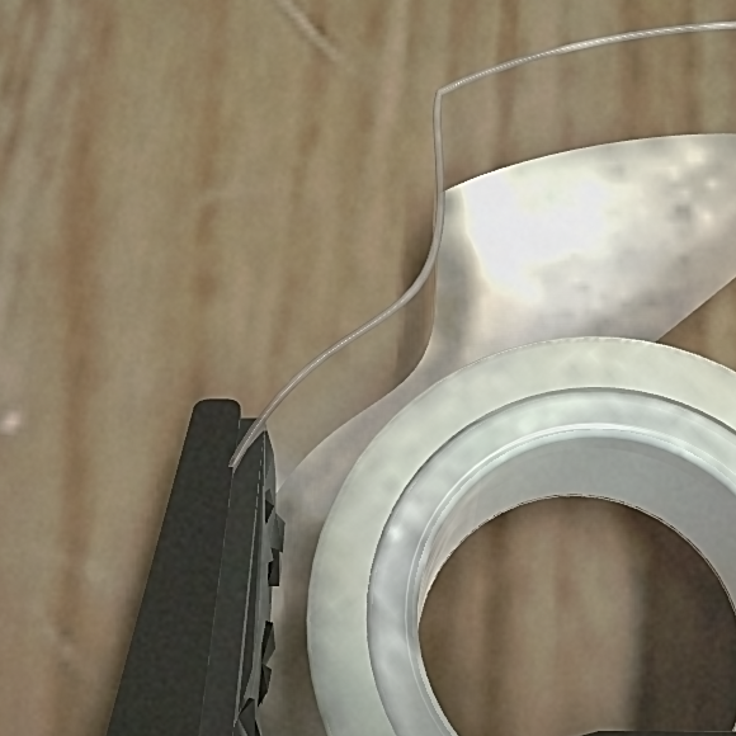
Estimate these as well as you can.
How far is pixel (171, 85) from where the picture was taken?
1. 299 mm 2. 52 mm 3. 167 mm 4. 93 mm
3

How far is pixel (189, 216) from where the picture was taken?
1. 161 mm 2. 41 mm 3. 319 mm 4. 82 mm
1

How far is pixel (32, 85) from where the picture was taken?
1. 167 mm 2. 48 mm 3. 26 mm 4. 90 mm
1

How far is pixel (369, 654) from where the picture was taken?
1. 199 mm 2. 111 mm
2

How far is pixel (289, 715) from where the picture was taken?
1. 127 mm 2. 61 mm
1

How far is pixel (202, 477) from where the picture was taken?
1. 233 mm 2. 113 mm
2

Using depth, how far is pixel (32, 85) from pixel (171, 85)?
16 mm.

